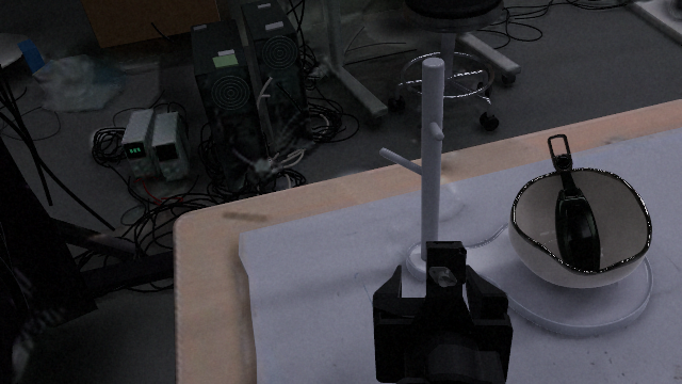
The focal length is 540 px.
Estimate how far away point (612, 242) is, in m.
0.595
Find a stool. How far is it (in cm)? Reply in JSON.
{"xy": [437, 12], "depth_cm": 168.9}
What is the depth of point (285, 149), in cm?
205.7
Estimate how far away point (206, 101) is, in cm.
170.2
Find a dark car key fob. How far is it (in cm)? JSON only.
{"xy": [573, 208], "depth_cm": 57.1}
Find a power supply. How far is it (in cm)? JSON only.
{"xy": [171, 130], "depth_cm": 196.5}
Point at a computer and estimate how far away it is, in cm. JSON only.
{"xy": [231, 140], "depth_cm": 181.2}
